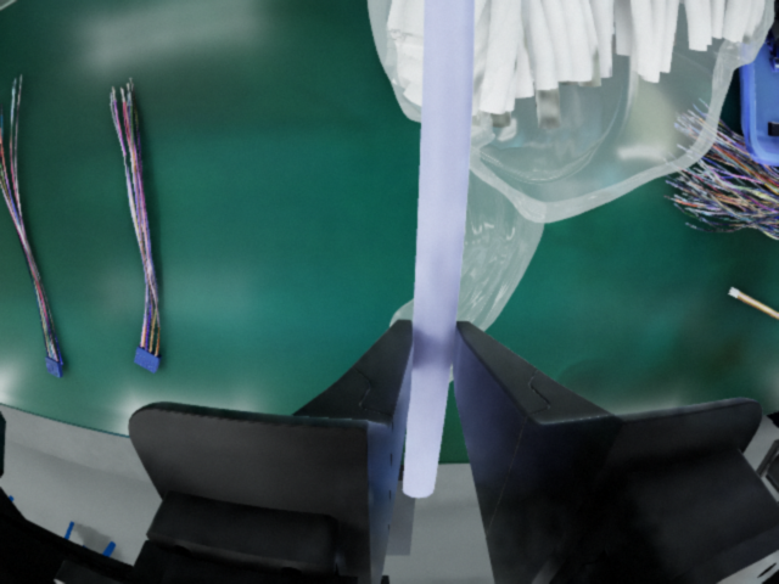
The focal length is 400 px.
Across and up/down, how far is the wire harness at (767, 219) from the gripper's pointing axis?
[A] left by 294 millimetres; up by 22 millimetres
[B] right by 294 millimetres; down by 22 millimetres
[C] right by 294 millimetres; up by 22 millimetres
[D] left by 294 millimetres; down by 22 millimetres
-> C
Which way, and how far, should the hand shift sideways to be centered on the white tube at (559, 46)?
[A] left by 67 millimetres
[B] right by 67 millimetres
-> B
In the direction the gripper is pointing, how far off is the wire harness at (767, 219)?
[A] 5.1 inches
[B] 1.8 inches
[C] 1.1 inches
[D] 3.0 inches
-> A
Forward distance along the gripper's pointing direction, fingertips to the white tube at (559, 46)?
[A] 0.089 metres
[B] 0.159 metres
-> A
